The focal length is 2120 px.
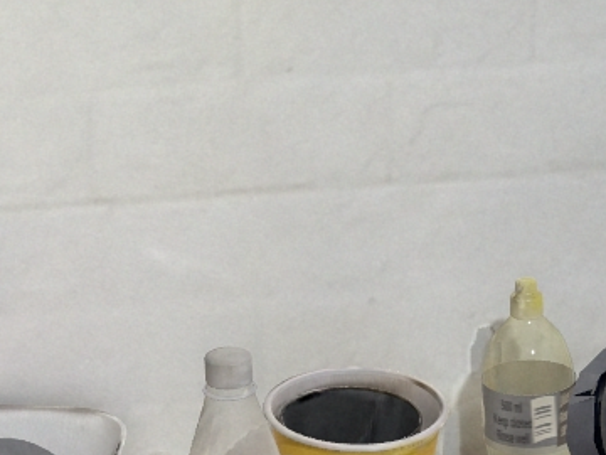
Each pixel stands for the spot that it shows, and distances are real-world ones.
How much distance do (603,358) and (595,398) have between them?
2.9 cm

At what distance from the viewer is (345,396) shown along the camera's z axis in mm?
1374

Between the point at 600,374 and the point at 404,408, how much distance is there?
0.662 metres

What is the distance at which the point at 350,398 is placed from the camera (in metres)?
1.374

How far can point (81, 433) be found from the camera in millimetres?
1451

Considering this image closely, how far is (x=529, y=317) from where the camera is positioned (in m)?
1.377

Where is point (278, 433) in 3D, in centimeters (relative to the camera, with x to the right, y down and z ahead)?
(-1.5, 12.8, 131.5)

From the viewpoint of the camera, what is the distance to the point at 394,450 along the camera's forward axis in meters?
1.290

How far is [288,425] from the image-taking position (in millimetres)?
1350

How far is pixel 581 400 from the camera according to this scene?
714 mm

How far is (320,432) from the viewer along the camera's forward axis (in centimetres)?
137.5

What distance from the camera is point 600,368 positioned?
70.9 centimetres

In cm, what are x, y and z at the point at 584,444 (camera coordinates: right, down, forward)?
(9.4, 7.2, 70.6)

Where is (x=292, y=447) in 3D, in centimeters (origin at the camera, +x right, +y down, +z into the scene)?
(-0.7, 13.6, 130.4)
